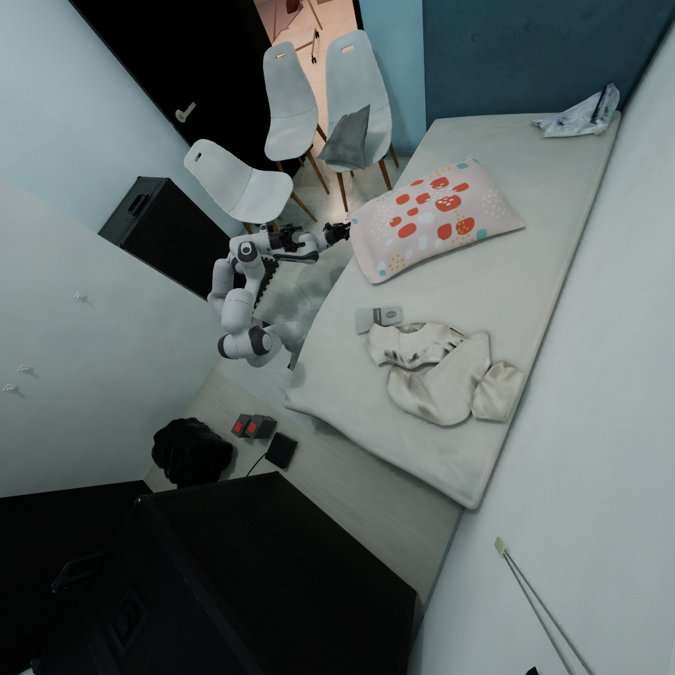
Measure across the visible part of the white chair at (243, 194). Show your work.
Actual size ≈ 43.9 cm
Edge pixels: (227, 213), (266, 170)
Apparent size = sqrt((266 - 227)^2 + (213 - 170)^2) = 58 px
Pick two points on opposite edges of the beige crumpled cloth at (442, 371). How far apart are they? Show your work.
Actual size ≈ 38.0 cm
Edge pixels: (434, 423), (451, 326)
Apparent size = sqrt((451 - 434)^2 + (423 - 326)^2) = 98 px
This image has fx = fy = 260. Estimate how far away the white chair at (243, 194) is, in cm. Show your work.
Depth = focal length * actual size / apparent size = 260 * 43.9 / 58 = 196.8 cm
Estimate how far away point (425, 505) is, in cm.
124.2
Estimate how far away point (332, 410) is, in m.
1.152
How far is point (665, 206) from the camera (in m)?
0.493
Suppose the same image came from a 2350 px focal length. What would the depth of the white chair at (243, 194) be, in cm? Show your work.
Depth = focal length * actual size / apparent size = 2350 * 43.9 / 58 = 1778.7 cm
